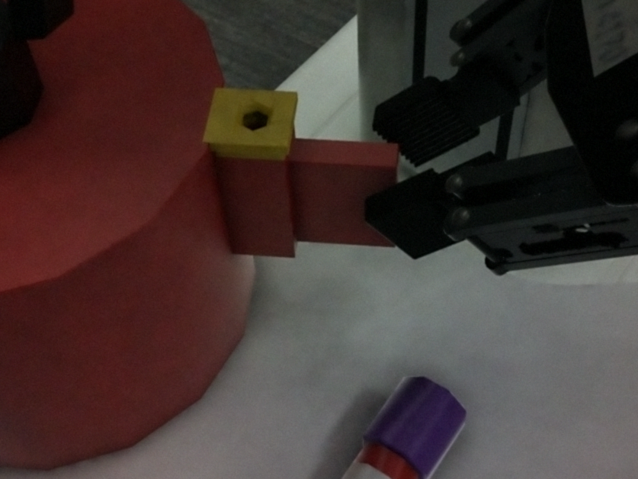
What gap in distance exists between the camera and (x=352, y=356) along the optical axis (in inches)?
11.39

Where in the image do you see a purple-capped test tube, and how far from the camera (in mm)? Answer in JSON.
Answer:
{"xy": [428, 424], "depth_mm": 254}

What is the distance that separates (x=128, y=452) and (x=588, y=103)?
0.511 feet

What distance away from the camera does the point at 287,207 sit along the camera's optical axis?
24.9cm

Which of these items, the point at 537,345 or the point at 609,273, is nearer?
the point at 537,345

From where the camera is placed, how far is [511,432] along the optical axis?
0.273 meters

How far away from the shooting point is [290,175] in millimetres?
245

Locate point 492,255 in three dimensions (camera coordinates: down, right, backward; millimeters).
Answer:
(3, 37, -213)

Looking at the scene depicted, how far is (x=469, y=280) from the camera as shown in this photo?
303 millimetres

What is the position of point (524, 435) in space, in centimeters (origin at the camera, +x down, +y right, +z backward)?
(5.3, 5.6, -27.2)

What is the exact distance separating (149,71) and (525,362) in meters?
0.131

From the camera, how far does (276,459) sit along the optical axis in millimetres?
271

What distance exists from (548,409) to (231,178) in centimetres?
10.9

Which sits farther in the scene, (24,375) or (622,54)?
(24,375)

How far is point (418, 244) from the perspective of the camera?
0.235 metres

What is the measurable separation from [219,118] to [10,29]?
0.050m

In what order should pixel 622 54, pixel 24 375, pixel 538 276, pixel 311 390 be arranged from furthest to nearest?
pixel 538 276, pixel 311 390, pixel 24 375, pixel 622 54

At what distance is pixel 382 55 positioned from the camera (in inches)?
30.14
